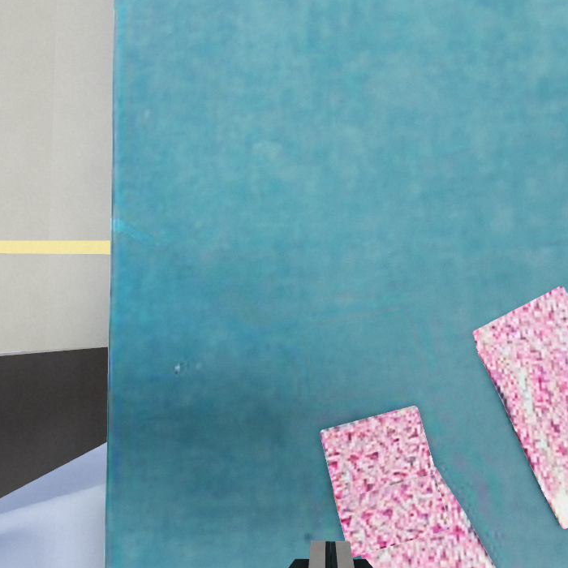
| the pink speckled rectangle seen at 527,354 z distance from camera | 10.6 inches |
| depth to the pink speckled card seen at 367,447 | 10.9 inches |
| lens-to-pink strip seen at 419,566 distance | 10.2 inches |
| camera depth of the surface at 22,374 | 16.0 inches |
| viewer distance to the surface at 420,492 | 10.5 inches |
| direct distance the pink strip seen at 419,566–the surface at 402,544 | 0.9 inches |
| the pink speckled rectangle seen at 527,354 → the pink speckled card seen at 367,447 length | 6.3 inches |
